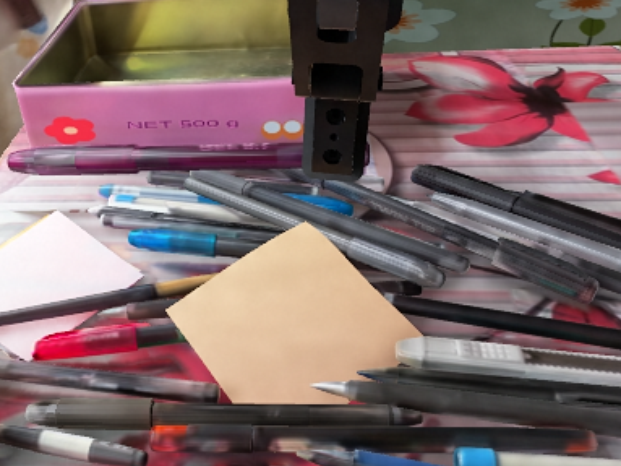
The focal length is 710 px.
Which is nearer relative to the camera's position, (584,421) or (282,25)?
(584,421)

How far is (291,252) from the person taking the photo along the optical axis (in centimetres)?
33.1

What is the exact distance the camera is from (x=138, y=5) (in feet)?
1.753

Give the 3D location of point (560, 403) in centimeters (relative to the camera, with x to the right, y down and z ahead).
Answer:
(8.9, 6.1, 28.2)

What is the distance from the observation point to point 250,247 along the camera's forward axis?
0.353 metres

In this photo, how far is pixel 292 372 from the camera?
0.298 m

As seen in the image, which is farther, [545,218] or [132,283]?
[545,218]

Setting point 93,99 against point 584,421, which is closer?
point 584,421

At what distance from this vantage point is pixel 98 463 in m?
0.264

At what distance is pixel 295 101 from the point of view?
41.2cm

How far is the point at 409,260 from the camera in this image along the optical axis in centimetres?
31.9

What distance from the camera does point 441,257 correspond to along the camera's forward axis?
1.071ft

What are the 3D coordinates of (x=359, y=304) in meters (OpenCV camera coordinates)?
(0.020, 0.031, 0.319)

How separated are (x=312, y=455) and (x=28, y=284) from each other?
0.549 ft

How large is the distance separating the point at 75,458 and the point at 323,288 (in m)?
0.126

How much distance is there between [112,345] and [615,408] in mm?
195

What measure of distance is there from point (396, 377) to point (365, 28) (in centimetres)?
15.6
